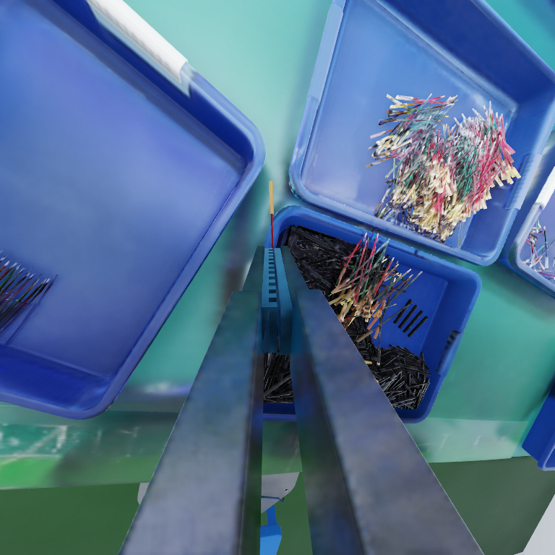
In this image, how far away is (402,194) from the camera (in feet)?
0.464

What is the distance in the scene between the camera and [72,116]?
0.099 metres

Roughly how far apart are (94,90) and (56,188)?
62mm

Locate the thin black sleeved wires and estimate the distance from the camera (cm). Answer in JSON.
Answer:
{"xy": [13, 311], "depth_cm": 10.6}

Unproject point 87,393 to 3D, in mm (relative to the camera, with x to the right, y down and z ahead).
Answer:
(-131, 80, 116)

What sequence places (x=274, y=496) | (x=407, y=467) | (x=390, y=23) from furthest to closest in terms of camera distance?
(x=274, y=496) > (x=390, y=23) > (x=407, y=467)

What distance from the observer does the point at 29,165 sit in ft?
0.323

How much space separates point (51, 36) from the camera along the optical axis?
92mm

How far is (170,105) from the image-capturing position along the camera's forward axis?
10.7 centimetres

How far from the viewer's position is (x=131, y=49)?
0.300 feet

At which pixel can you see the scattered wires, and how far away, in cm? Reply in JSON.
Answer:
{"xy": [545, 248], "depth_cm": 20.3}

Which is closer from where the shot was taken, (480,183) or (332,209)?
(332,209)

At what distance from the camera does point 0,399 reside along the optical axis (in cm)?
9.6

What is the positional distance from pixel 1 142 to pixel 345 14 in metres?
0.232

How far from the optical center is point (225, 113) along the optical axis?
0.316 ft

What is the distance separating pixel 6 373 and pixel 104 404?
0.058 m

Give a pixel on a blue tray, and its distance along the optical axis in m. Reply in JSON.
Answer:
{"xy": [77, 121], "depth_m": 0.100}

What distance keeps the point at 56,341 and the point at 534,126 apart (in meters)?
0.430

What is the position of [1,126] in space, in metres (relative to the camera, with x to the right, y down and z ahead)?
(-0.154, -0.084, 0.093)

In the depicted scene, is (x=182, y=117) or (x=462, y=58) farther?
(x=462, y=58)
